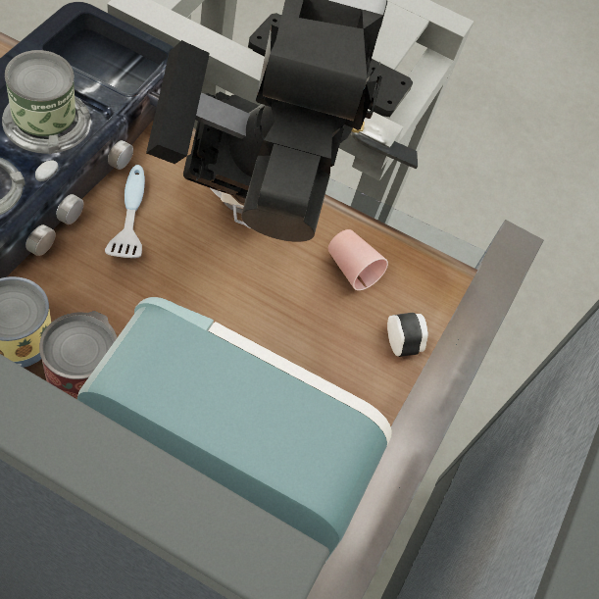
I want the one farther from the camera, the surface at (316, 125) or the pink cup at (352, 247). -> pink cup at (352, 247)
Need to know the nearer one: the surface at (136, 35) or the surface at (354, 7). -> surface at (354, 7)
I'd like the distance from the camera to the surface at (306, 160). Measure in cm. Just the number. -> 58.1
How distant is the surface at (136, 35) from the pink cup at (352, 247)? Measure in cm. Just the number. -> 35.1
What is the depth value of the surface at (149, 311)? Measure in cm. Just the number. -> 60.6
